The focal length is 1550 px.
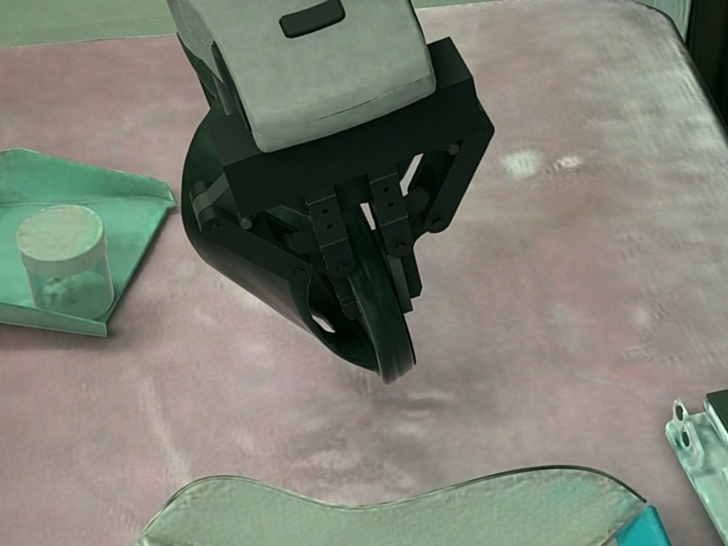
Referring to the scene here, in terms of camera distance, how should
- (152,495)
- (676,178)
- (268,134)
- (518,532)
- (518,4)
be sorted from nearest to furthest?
(268,134), (518,532), (152,495), (676,178), (518,4)

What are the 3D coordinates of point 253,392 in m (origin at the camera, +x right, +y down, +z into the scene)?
(-0.060, 0.065, 0.847)

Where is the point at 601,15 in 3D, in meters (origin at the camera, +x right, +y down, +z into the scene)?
(0.170, -0.184, 1.112)

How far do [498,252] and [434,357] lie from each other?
3.79 inches

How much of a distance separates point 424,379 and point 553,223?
6.06 inches

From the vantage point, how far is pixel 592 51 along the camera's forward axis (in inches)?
42.22

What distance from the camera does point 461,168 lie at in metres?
0.643

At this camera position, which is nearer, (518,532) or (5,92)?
(518,532)

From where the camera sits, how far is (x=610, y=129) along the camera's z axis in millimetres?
1010

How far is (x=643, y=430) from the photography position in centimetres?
81.8

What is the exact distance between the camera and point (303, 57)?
1.668 feet

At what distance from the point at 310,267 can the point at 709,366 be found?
11.52 inches

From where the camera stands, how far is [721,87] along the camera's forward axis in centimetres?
152.8

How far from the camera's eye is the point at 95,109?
1049 mm

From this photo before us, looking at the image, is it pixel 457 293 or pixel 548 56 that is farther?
pixel 548 56

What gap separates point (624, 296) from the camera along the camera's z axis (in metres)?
0.895

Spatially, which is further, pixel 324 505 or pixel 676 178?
pixel 676 178

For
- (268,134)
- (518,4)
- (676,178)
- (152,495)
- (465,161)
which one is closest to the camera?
(268,134)

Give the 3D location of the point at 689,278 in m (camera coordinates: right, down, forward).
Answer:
(0.189, 0.003, 0.901)

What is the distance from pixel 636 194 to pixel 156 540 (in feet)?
1.432

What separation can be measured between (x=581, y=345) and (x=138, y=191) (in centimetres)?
29.5

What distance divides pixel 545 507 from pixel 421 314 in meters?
0.229

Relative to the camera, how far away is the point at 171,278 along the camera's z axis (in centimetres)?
92.1
